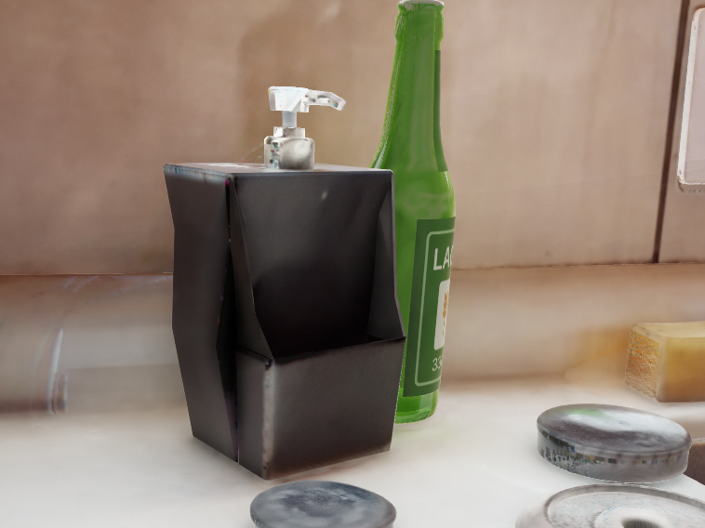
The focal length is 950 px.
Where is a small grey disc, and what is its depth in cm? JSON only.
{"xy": [290, 508], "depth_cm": 40.9}
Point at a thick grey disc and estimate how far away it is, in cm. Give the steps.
Position in the image: (586, 445)
Endpoints: (537, 434), (689, 452)
Span in the image = sqrt((689 - 537)^2 + (452 - 434)^2) = 153 px
Physical span ≈ 7.8 cm
Distance = focal length * physical span / span in the image = 950 * 7.8 / 153 = 48.4 cm
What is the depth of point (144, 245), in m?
0.594
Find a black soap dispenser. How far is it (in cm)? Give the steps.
Position in the image: (262, 344)
Endpoints: (270, 87), (299, 473)
Span in the image = sqrt((299 - 270)^2 + (473 - 87)^2) = 387 px
Physical span ≈ 19.9 cm
Distance = focal length * physical span / span in the image = 950 * 19.9 / 387 = 48.9 cm
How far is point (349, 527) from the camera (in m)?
0.396
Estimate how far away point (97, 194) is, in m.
0.578
